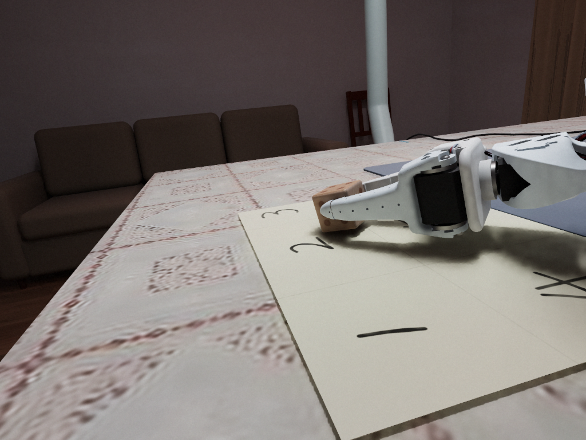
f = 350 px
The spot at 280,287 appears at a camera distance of one hundred eighty-seven millimetres.
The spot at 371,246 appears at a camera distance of two hundred twenty-eight millimetres.
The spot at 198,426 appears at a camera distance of one hundred eleven millimetres.
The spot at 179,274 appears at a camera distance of two hundred twenty-two millimetres.
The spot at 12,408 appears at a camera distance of one hundred twenty-six millimetres.
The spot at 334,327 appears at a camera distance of one hundred forty-nine millimetres.
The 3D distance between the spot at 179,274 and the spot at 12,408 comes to one hundred six millimetres.
